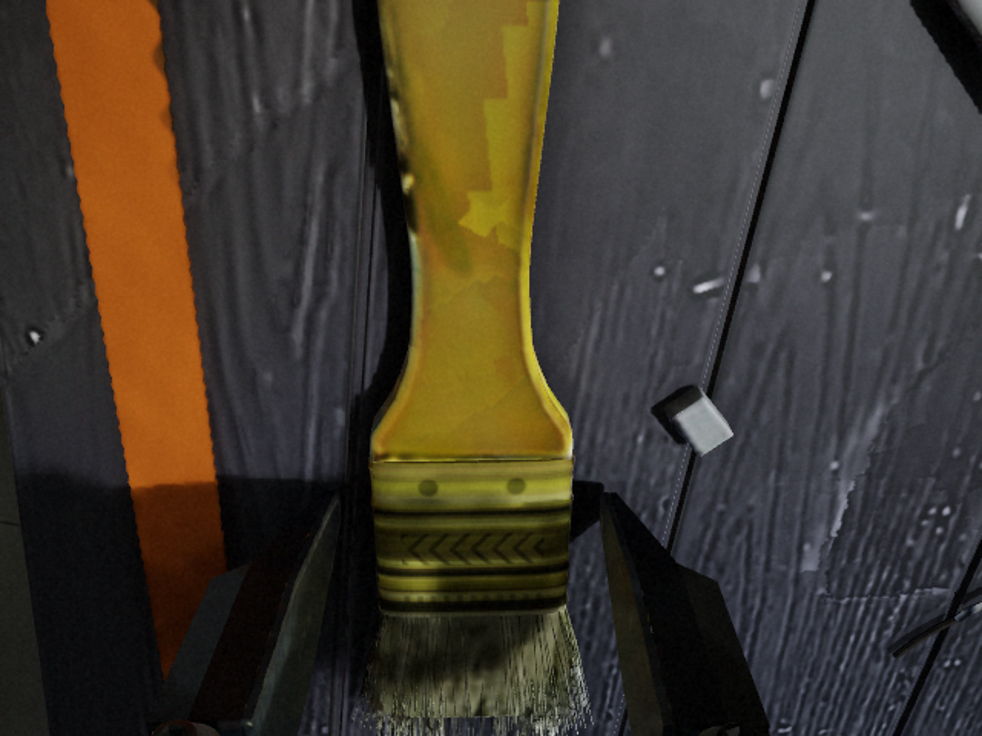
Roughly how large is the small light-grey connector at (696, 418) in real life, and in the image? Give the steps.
Physical size ≈ 1.1 cm
Opposite edges: (679, 397), (717, 445)
Size in pixels = √((717 − 679)² + (445 − 397)²) = 61 px
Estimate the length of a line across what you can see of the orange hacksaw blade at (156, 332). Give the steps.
Physical size ≈ 1.6 cm
Opposite edges: (104, 340), (199, 326)
Size in pixels = √((199 − 104)² + (340 − 326)²) = 96 px
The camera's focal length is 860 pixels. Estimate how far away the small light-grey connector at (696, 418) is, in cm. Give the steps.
Depth = focal length × physical size ÷ size in pixels = 860 × 1.1 ÷ 61 = 15.5 cm
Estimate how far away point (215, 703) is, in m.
0.102
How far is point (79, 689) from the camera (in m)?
0.179
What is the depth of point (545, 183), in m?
0.134
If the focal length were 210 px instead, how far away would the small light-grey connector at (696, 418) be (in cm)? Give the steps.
Depth = focal length × physical size ÷ size in pixels = 210 × 1.1 ÷ 61 = 3.8 cm
